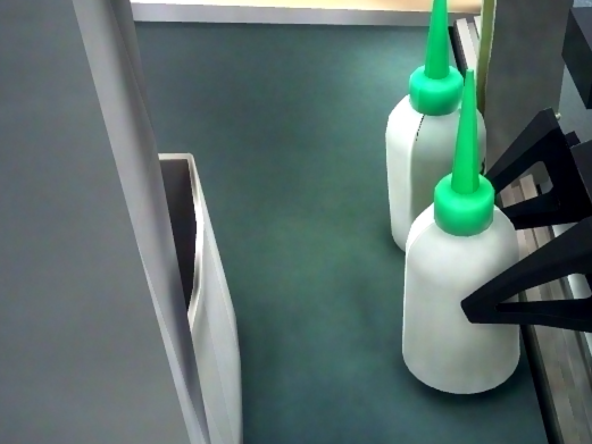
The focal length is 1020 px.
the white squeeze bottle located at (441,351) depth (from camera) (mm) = 508
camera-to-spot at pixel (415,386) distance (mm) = 543
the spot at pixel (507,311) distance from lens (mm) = 481
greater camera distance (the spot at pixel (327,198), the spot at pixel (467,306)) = spot at pixel (327,198)
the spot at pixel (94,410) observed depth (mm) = 246
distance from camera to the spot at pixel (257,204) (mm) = 661
